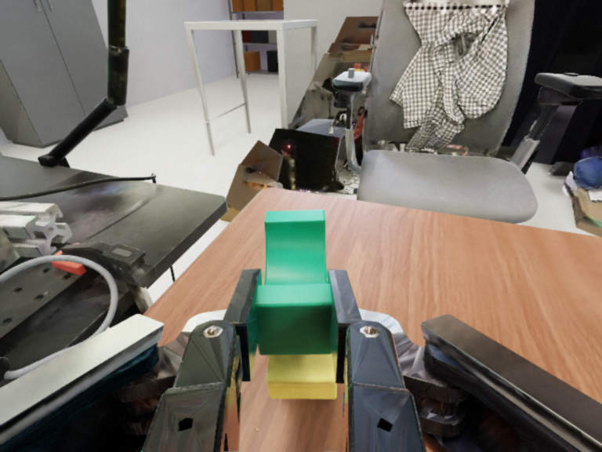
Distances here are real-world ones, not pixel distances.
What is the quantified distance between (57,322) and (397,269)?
0.905ft

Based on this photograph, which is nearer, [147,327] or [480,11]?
[147,327]

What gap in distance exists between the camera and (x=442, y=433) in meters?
0.074

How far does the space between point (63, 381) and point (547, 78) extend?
1.076 meters

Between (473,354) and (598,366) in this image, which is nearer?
(473,354)

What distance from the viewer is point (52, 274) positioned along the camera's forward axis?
280 mm

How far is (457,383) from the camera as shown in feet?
0.223

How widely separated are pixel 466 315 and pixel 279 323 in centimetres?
15.5

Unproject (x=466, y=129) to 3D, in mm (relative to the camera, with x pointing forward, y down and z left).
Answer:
(1086, -335, -579)

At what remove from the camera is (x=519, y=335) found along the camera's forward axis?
0.194 metres

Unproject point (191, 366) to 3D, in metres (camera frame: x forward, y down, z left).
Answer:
(0.068, 0.031, 0.024)

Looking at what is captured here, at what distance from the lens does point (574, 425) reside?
0.165 ft

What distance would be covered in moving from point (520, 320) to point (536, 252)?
88 mm

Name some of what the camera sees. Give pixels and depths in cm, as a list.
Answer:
- grey chair [417,95]: 105.5 cm
- green arch block [292,238]: 14.9 cm

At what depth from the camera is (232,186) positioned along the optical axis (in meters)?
1.510

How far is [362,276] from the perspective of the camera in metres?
0.239

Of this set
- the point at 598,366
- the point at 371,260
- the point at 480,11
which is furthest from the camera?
the point at 480,11

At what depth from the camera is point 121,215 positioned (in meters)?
0.382
